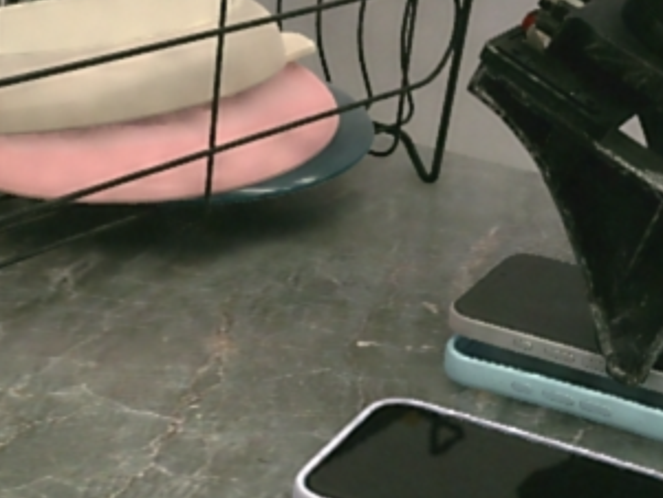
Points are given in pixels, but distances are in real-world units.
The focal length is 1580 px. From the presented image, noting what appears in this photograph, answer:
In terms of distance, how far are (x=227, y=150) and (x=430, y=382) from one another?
0.147 m

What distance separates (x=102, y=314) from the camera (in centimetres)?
62.6

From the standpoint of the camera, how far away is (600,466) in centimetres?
51.4

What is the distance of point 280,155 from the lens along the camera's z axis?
2.241 ft

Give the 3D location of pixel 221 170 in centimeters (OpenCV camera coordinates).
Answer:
(-4.6, -3.3, 66.4)

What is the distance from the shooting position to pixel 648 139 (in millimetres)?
606

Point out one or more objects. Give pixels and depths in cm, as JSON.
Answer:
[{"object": "blue plate", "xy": [344, 144], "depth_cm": 72.1}]

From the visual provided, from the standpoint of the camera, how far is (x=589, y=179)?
0.534m

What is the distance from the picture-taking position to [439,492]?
49.4 centimetres

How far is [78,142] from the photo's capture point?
662mm

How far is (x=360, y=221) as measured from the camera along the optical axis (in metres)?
0.736

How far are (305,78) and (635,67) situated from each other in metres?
0.256

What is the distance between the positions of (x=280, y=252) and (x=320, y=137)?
0.055 metres

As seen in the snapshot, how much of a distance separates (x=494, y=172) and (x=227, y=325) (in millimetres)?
234

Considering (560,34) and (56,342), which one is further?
(56,342)

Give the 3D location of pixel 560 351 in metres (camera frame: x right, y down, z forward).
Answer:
(0.082, 0.037, 0.566)
